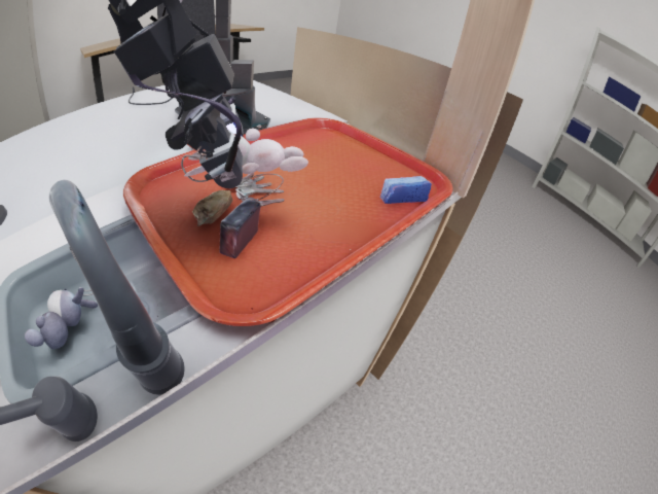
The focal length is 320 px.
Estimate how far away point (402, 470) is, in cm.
76.8
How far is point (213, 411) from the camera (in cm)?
33.0
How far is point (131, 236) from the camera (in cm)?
33.4
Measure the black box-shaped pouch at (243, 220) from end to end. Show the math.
Actual span ≈ 6.3 cm
Edge pixels: (219, 252), (258, 202)
Span in pixels = √((258 - 219)² + (252 - 202)²) = 63 px
